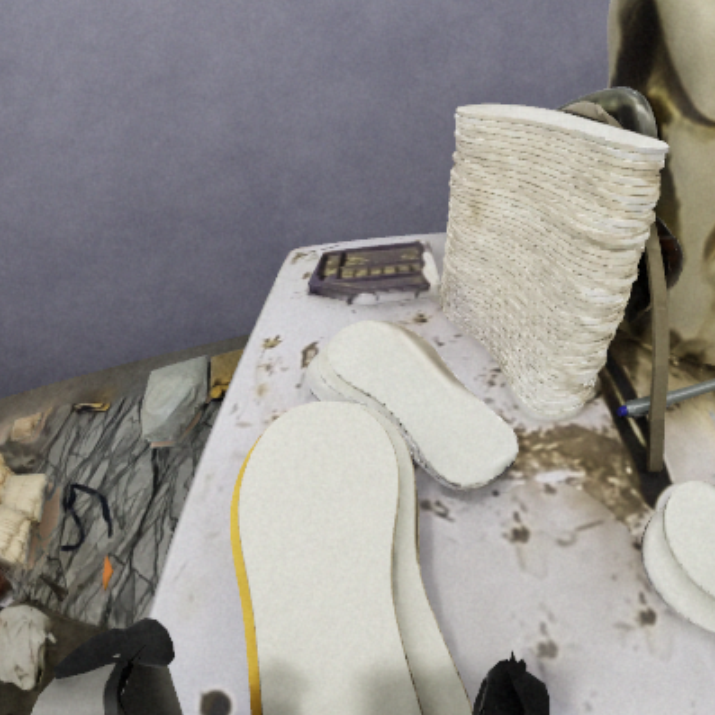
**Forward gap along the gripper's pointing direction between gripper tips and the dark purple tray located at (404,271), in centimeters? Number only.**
32.3

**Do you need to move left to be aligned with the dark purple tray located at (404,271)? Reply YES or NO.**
NO

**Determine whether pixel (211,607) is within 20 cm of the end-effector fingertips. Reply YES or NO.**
YES

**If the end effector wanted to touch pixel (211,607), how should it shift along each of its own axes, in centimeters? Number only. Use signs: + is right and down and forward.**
-7.3, 5.7, 10.6

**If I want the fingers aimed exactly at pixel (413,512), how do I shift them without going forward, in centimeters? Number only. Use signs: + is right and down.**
3.4, -1.8

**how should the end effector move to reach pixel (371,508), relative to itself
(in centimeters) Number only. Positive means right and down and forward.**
1.5, -2.2, 7.7

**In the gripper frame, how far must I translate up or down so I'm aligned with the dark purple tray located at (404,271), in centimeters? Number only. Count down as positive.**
-16.2

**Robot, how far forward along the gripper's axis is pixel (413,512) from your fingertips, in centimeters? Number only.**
8.1

